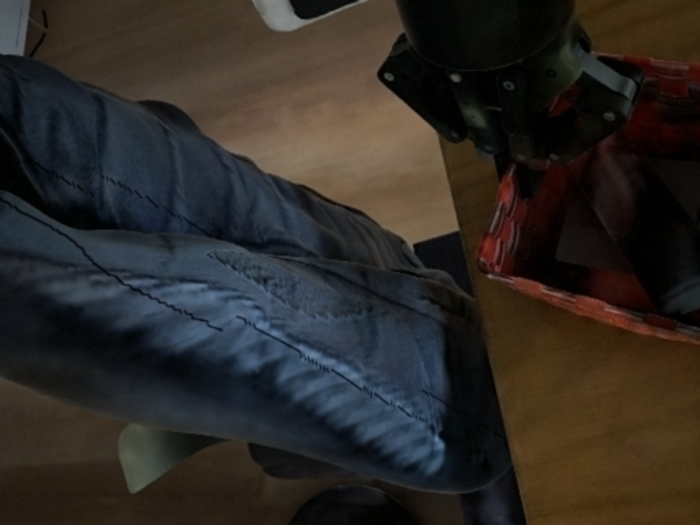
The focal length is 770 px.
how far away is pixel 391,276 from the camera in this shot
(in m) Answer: Roughly 0.50 m.
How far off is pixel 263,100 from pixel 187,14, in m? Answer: Roughly 0.39 m.
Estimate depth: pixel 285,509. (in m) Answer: Roughly 1.54 m.
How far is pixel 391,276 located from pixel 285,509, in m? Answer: Roughly 1.15 m.
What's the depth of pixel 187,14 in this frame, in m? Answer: Roughly 2.03 m.
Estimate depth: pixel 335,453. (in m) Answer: Roughly 0.43 m.
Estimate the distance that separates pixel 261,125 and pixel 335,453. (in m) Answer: Roughly 1.47 m.
